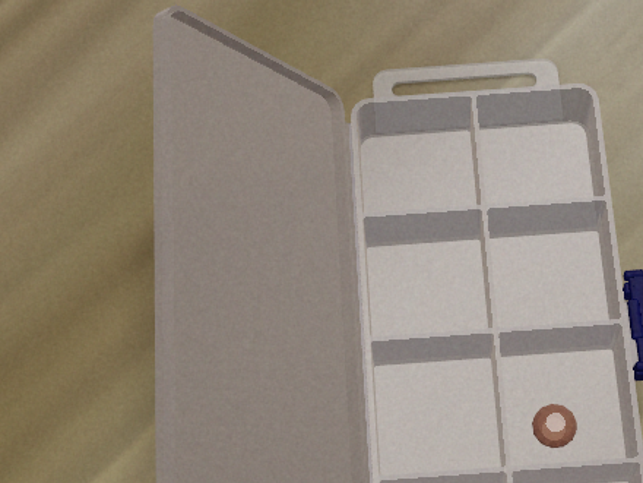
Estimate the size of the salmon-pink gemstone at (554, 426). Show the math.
Actual size: about 1.1 cm
Edges: (554, 403), (554, 447)
Size in the image = 447 - 403 = 44 px
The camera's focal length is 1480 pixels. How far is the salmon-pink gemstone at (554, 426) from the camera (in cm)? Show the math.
Depth = focal length * actual size / size in the image = 1480 * 1.1 / 44 = 37.0 cm
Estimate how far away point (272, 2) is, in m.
0.42
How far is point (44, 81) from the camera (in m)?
0.41
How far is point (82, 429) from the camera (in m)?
0.38
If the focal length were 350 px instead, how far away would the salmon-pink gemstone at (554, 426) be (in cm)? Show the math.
Depth = focal length * actual size / size in the image = 350 * 1.1 / 44 = 8.8 cm
